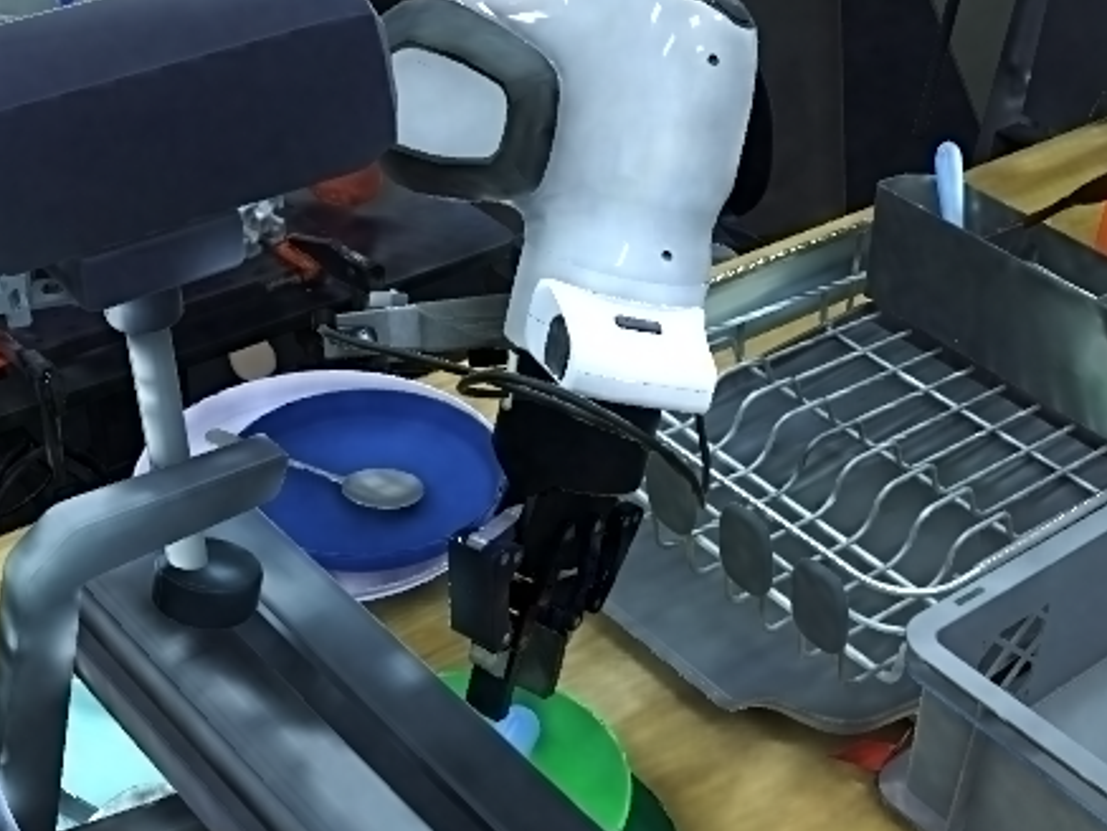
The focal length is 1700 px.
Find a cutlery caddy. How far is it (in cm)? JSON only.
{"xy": [938, 287], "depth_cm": 119.3}
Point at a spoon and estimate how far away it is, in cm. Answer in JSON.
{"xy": [378, 487], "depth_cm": 111.6}
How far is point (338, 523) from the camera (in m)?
1.089
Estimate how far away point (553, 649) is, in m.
0.848
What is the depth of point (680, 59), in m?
0.706
